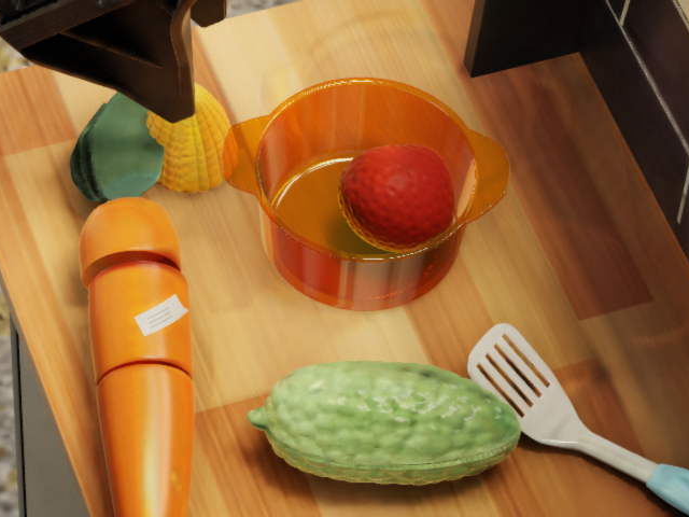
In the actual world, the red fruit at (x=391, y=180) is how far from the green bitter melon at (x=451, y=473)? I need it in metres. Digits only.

0.114

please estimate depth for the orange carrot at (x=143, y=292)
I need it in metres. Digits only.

1.126

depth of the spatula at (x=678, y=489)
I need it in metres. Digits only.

1.120

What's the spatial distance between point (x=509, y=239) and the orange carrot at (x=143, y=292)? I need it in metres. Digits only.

0.150

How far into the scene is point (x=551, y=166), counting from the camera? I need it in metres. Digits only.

1.217

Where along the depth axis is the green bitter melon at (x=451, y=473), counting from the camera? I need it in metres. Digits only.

1.109

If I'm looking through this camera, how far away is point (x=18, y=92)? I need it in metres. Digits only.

1.225

